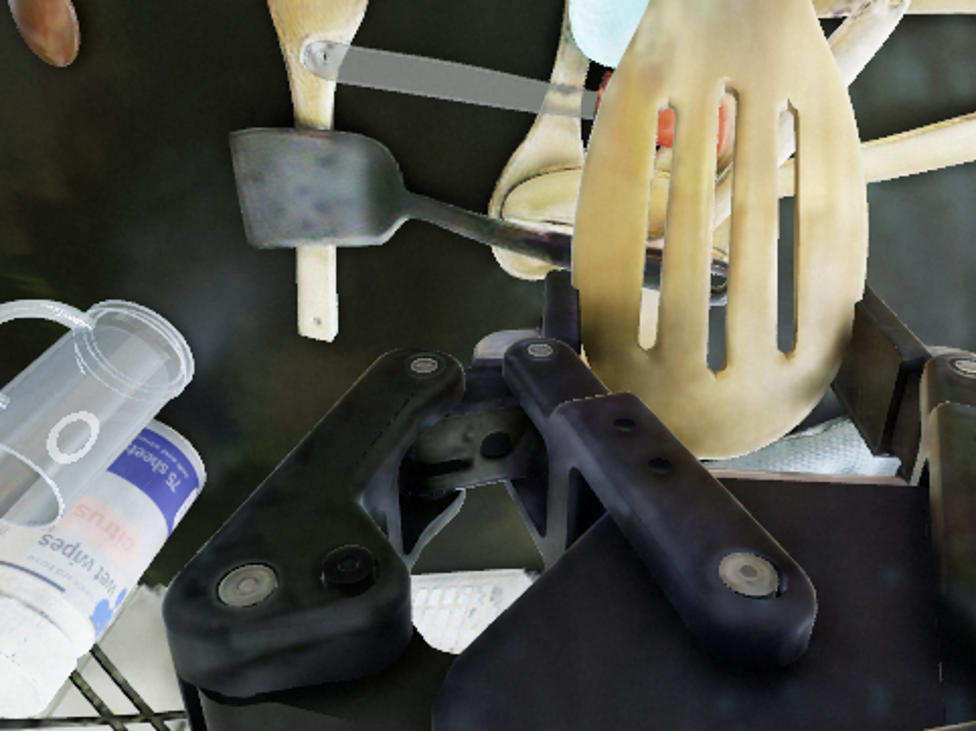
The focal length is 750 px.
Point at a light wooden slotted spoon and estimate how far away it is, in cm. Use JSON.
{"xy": [742, 25], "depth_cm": 14.6}
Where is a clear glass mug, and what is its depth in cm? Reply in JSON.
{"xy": [82, 403], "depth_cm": 50.0}
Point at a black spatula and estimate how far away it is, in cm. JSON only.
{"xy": [280, 183], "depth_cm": 46.7}
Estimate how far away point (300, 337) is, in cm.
56.5
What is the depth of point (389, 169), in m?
0.470
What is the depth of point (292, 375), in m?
0.589
